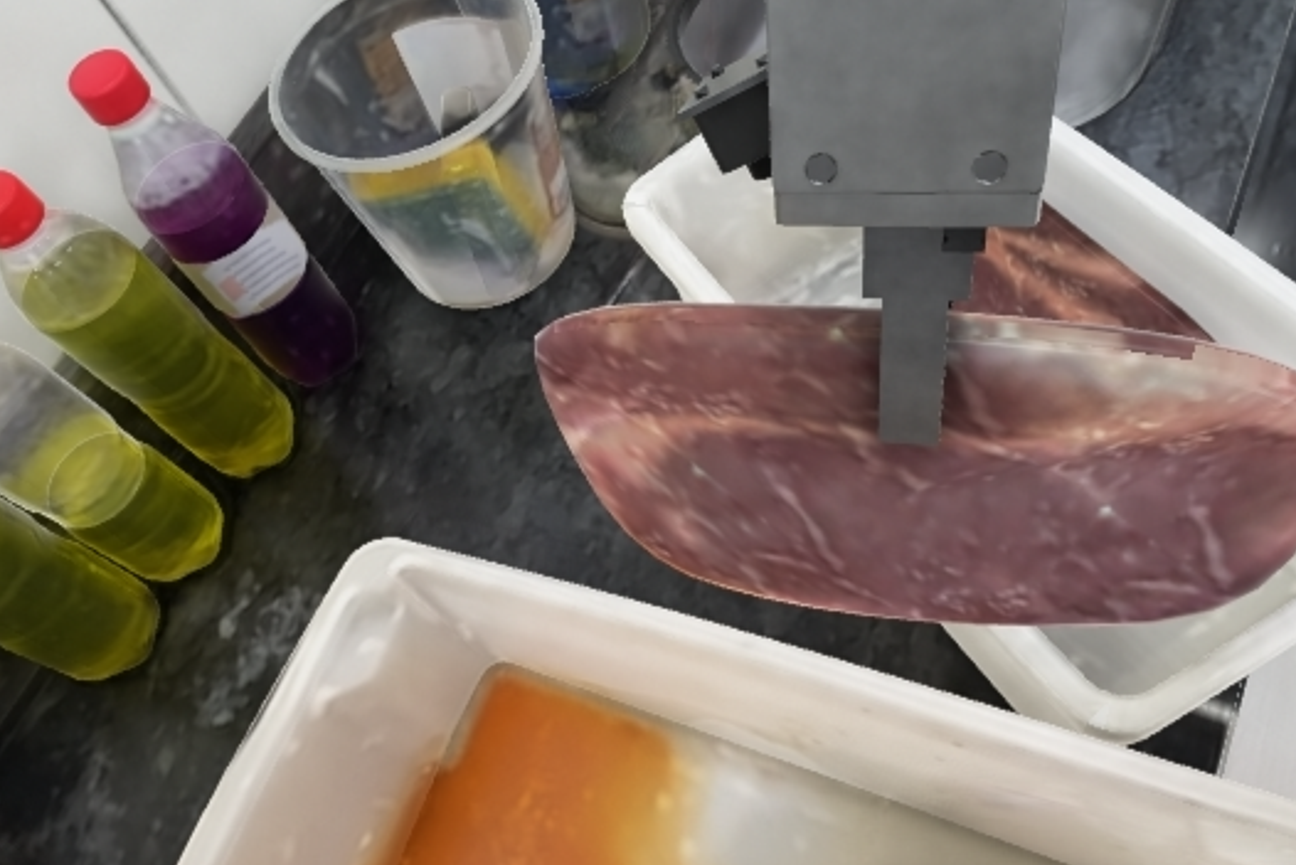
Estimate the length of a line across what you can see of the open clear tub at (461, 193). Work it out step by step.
True size ≈ 13.5 cm
Edge pixels: (355, 213), (541, 43)
Apparent size = √((541 − 355)² + (213 − 43)²) = 252 px
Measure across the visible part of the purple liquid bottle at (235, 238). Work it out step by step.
True size ≈ 5.9 cm
Edge pixels: (190, 278), (276, 204)
Apparent size = √((276 − 190)² + (278 − 204)²) = 113 px
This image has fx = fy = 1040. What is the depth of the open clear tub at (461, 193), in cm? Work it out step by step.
Distance from the camera = focal length × true size / apparent size = 1040 × 13.5 / 252 = 55.7 cm
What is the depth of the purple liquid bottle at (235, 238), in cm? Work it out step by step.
Distance from the camera = focal length × true size / apparent size = 1040 × 5.9 / 113 = 54.3 cm
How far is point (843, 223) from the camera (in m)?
0.18
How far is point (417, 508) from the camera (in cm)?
59.1
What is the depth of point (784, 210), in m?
0.18
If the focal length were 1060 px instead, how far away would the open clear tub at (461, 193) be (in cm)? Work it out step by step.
Distance from the camera = focal length × true size / apparent size = 1060 × 13.5 / 252 = 56.8 cm
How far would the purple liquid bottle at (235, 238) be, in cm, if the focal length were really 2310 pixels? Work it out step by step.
Distance from the camera = focal length × true size / apparent size = 2310 × 5.9 / 113 = 120.6 cm
